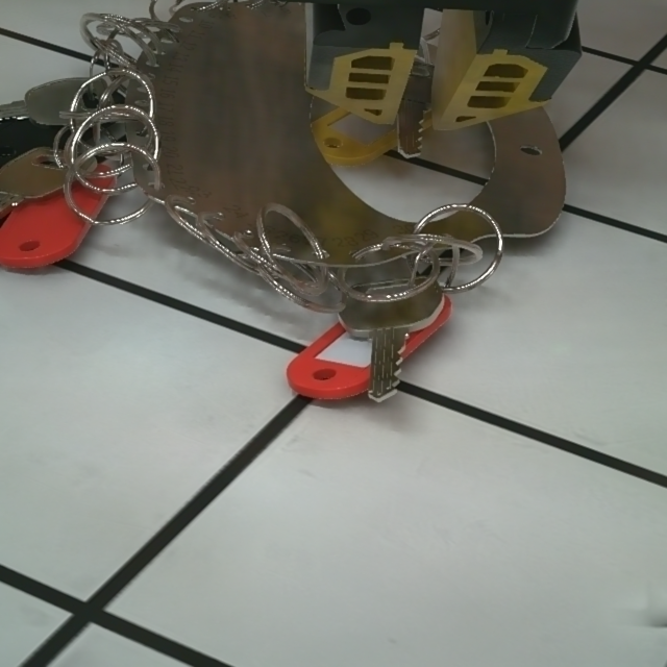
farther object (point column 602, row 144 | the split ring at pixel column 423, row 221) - Point column 602, row 144.
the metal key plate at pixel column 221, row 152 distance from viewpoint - 0.469 metres.
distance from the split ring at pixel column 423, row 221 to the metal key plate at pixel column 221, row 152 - 0.058 metres.
